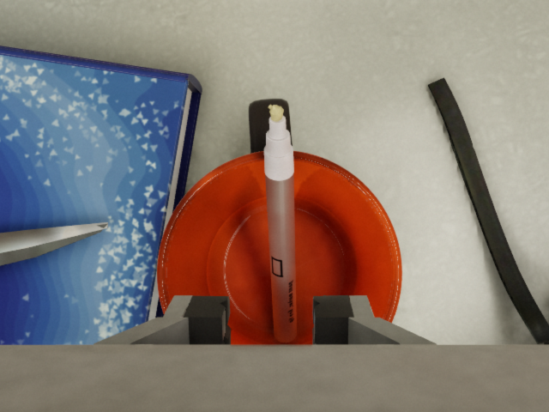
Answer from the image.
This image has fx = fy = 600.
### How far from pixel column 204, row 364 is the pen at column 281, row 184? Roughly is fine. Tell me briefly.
roughly 12 cm

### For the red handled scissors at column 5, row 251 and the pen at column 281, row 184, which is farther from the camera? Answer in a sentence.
The more distant is the red handled scissors.

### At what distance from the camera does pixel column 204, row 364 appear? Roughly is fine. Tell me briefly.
Somewhere near 10 cm.

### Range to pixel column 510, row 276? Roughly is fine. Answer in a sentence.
It's about 28 cm away.

